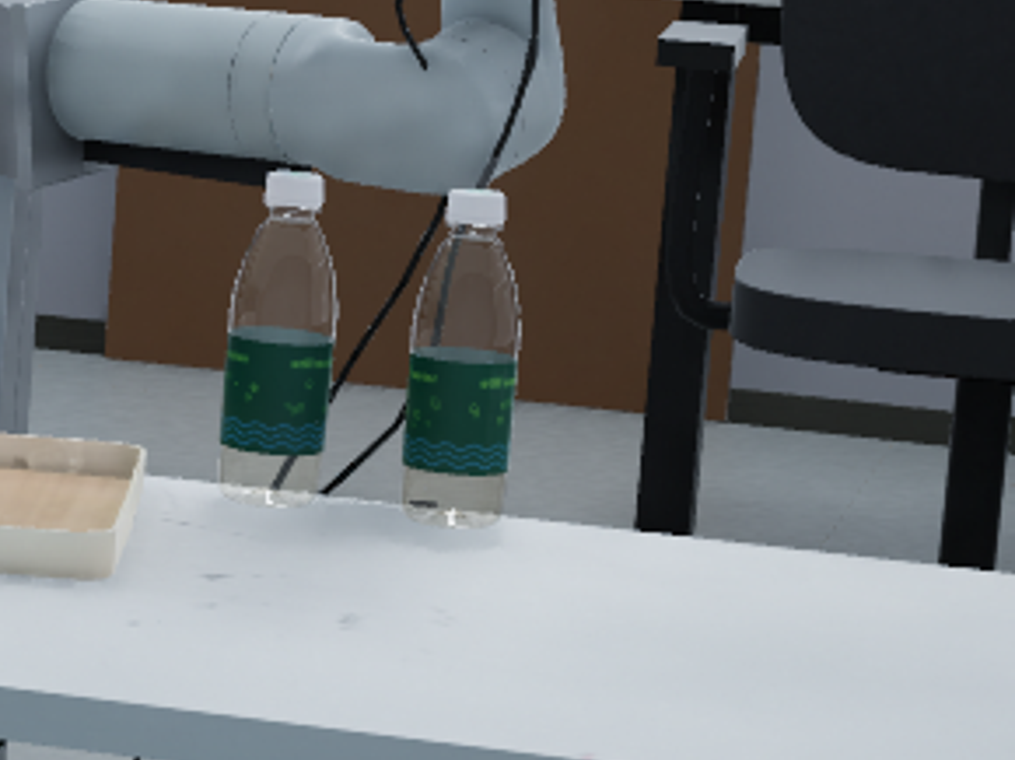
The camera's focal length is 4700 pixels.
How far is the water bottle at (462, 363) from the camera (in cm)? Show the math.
Physical size ≈ 17.0 cm
Edges: (449, 527), (475, 224)
Size in pixels = √((475 − 449)² + (527 − 224)²) = 304 px
Distance from the camera = focal length × physical size / size in pixels = 4700 × 17.0 / 304 = 262.8 cm
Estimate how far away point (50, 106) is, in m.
2.984
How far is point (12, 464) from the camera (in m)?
2.708
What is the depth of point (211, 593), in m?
2.414
